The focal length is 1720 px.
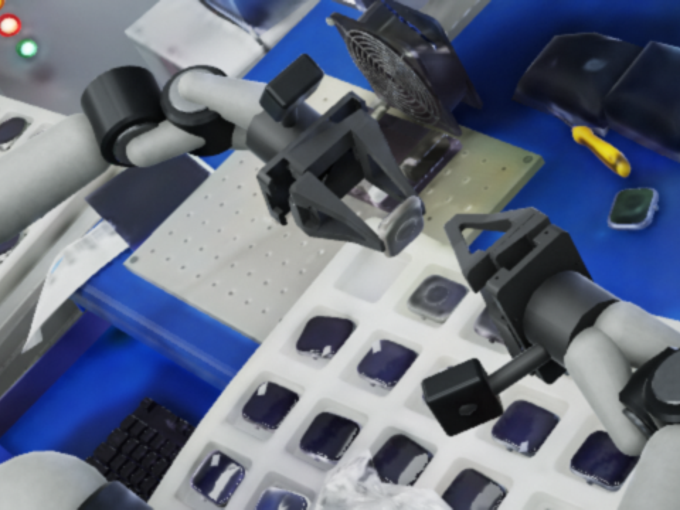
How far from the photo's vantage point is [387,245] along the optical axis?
4.172 ft

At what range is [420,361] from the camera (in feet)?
4.525

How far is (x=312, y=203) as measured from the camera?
50.03 inches

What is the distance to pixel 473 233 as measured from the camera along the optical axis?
1518mm

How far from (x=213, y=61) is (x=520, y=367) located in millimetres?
1397

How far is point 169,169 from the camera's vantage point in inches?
69.99

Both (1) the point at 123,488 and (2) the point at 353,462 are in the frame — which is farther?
(2) the point at 353,462

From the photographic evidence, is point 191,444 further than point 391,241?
Yes

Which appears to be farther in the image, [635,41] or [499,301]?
[635,41]

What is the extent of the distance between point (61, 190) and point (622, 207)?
470 mm

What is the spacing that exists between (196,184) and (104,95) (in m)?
0.400

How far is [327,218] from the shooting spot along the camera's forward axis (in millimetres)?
1310

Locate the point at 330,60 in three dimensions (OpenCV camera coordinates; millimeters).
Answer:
(-10, -203, 1795)

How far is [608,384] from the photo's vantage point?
1083 millimetres

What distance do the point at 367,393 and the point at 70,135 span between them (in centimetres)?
31.3

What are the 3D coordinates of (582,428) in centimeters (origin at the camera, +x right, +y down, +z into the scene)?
(18.0, 12.8, 127.5)

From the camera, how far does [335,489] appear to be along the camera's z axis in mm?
1331

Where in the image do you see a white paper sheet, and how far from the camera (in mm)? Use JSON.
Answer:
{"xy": [88, 255], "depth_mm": 1735}
